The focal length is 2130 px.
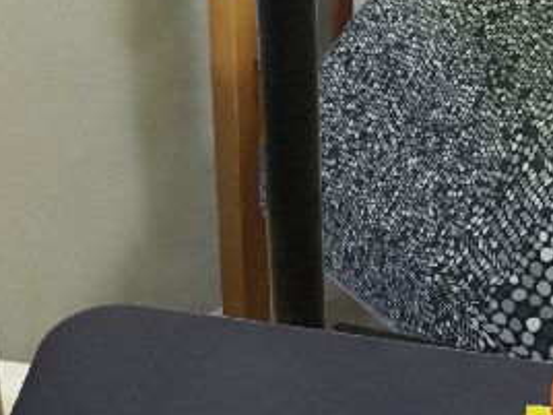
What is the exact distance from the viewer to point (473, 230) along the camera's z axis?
1745mm

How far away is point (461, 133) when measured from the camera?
5.818ft

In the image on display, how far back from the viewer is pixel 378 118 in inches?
72.02

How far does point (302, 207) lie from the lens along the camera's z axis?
4.140 feet

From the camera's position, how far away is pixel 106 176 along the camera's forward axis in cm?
223.4

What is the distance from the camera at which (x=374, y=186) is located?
1814 mm

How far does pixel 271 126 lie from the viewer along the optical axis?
1.226 metres

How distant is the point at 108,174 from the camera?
7.332ft

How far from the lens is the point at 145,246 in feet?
7.655

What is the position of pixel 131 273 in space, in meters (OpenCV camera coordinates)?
(-0.160, 0.072, 2.342)
